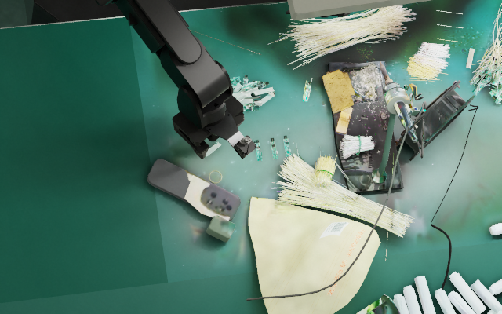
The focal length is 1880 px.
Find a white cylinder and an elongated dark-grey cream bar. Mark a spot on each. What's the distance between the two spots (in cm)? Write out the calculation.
White cylinder: at (456, 297), depth ≈ 311.3 cm
Elongated dark-grey cream bar: at (202, 198), depth ≈ 310.2 cm
Offset across the image ≈ 45.2 cm
Depth offset = 311.3 - 310.2 = 1.1 cm
Straight-line distance = √(offset across the image² + depth offset²) = √(45.2² + 1.1²) = 45.2 cm
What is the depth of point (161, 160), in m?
3.11
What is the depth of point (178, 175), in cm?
310.6
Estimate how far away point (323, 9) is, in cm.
264.8
